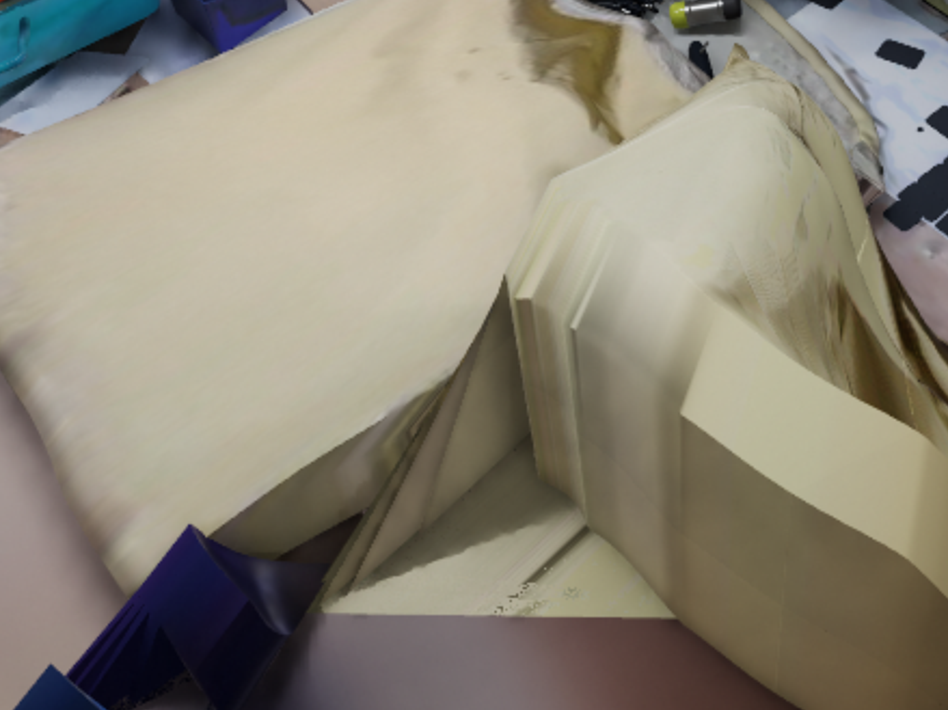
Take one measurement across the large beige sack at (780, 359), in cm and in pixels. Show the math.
True span ~ 37.3 cm
Edges: (721, 653), (830, 120)
Span in the image = sqrt((830 - 721)**2 + (653 - 120)**2) = 544 px
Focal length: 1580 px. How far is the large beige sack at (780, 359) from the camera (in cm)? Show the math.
Distance from the camera = focal length * true span / span in the image = 1580 * 37.3 / 544 = 108.3 cm
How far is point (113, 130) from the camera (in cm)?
135.9
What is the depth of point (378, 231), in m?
1.19
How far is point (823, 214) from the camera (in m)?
1.01
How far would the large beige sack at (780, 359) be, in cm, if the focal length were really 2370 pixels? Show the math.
Distance from the camera = focal length * true span / span in the image = 2370 * 37.3 / 544 = 162.5 cm
